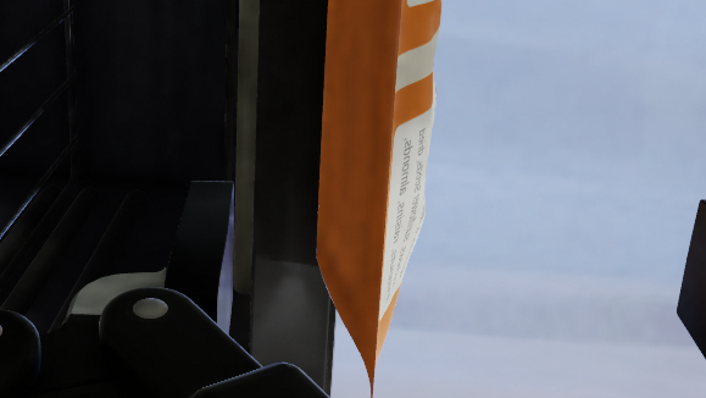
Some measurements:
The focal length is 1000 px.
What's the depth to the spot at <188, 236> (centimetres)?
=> 13.8 centimetres
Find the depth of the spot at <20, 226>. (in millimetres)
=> 399 millimetres
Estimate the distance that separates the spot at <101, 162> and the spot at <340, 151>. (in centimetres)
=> 27.3 centimetres
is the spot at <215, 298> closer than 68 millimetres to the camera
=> no
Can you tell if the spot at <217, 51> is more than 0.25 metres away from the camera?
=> yes
